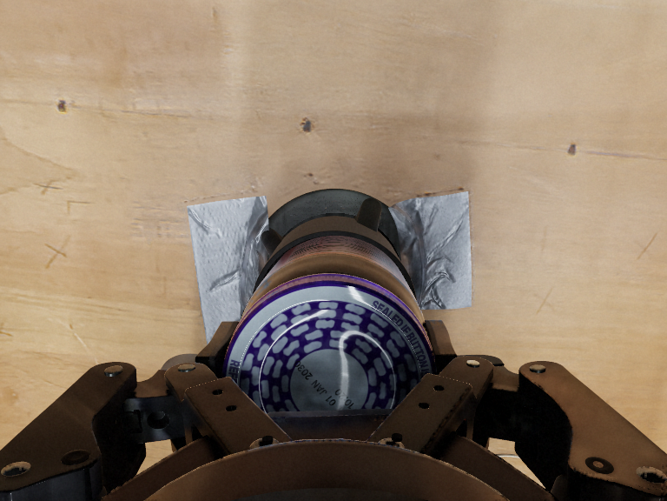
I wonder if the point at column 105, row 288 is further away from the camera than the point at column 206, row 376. yes
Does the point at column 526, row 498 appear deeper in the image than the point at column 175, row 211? no
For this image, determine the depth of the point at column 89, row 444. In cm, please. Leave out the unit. 11.0
